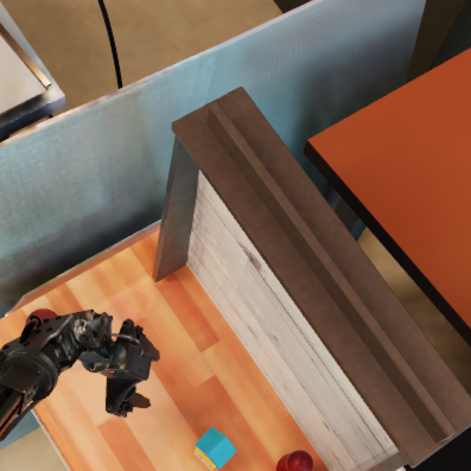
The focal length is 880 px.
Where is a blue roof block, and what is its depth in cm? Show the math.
Position in the image: (217, 444)
Endpoints: (204, 434), (228, 459)
Size in pixels = sqrt((228 - 204)^2 + (459 - 434)^2) = 35 px
True size ≈ 3.9 cm
Distance from the camera = focal length * true size / size in pixels = 880 * 3.9 / 35 = 98.1 cm
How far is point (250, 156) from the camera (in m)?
0.722
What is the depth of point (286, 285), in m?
0.726
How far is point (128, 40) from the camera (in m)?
1.818
